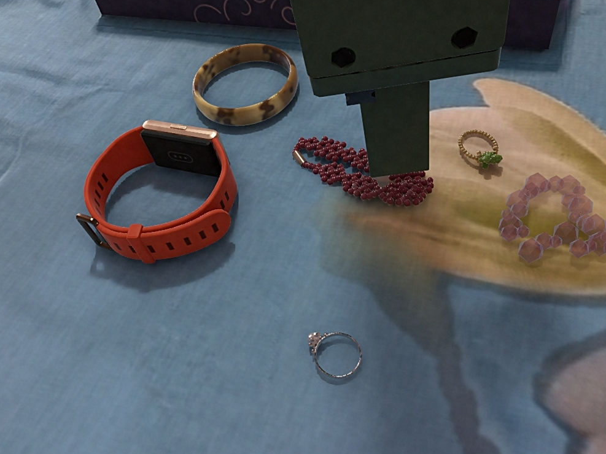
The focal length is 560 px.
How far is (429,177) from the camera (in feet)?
0.89

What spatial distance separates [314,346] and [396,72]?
5.13 inches

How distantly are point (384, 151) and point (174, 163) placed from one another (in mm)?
124

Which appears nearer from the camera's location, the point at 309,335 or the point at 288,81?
the point at 309,335

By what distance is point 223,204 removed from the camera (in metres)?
0.26

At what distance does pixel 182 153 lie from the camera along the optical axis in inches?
11.14

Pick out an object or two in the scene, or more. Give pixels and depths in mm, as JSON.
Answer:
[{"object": "brown mottled bangle", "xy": [245, 53], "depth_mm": 342}, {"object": "green stone ring", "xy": [493, 157], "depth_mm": 264}, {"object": "orange smartwatch", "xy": [150, 143], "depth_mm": 286}, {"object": "dark red beaded bracelet", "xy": [415, 188], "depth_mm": 266}, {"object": "pink bead bracelet", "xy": [532, 253], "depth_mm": 233}]

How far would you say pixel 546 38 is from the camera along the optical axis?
0.31 meters

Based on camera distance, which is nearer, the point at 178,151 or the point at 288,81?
the point at 178,151

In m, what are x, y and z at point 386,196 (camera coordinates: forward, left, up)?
(0.263, -0.039, 0.014)

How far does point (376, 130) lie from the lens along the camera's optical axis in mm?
208

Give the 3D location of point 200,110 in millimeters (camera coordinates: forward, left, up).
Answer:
(319, 59, 67)

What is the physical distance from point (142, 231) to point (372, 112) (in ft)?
0.38

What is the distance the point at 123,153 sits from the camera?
291 millimetres

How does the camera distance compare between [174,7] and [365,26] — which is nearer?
[365,26]

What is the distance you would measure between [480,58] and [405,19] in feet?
0.07

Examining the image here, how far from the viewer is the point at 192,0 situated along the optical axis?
1.213ft

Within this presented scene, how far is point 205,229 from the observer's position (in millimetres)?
253
